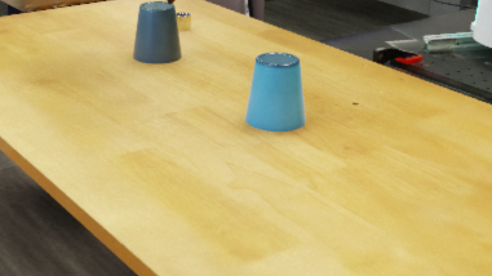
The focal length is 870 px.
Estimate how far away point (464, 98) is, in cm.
119.0
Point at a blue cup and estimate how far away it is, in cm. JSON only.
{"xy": [271, 72], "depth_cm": 106.5}
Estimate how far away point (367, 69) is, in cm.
131.1
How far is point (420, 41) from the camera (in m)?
1.563
